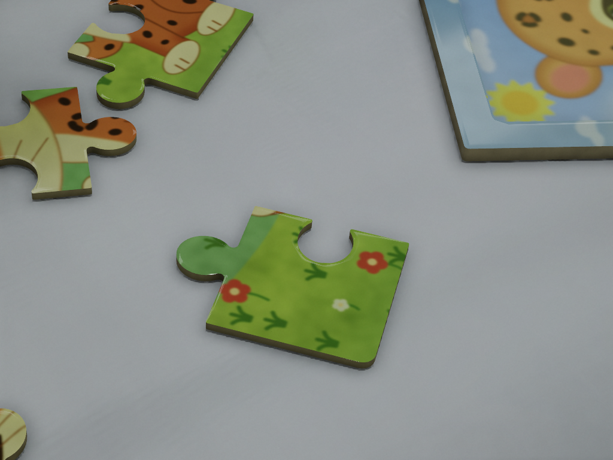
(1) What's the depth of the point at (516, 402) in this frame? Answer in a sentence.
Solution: Its depth is about 0.31 metres.
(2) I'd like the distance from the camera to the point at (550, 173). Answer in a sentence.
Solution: I'd estimate 0.36 metres.
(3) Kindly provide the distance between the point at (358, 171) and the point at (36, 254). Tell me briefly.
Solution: About 0.09 metres apart.
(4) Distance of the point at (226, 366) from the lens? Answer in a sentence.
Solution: I'd estimate 0.31 metres.
